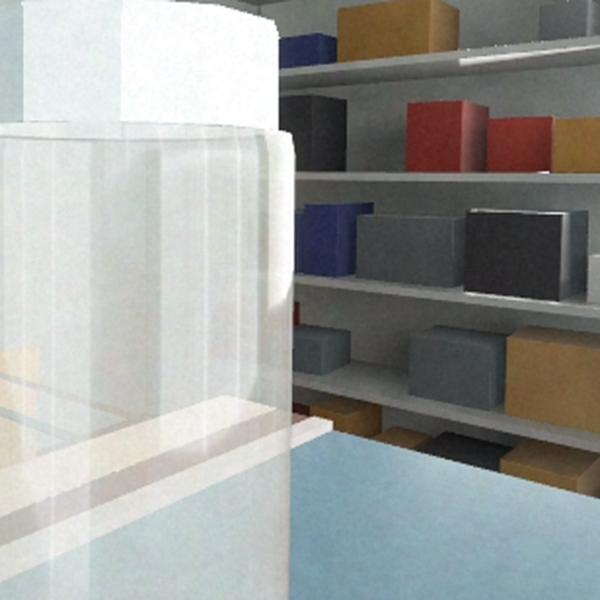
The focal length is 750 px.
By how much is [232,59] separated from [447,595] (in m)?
0.193

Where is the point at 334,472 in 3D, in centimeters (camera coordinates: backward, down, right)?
(-34.2, 7.0, 1.0)

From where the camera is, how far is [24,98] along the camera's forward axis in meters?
0.108

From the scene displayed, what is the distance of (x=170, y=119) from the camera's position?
11.2 cm

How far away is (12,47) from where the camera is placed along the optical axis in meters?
0.108

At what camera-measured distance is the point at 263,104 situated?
0.415ft

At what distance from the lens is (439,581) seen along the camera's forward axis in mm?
260

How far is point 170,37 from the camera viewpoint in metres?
0.110

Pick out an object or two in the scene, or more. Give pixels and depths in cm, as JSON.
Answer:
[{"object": "clear plastic jar", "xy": [115, 308], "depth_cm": 11.1}]

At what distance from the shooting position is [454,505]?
0.318 meters

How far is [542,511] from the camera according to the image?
12.54 inches

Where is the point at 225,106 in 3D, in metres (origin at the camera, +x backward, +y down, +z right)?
(-0.117, -0.032, -0.013)
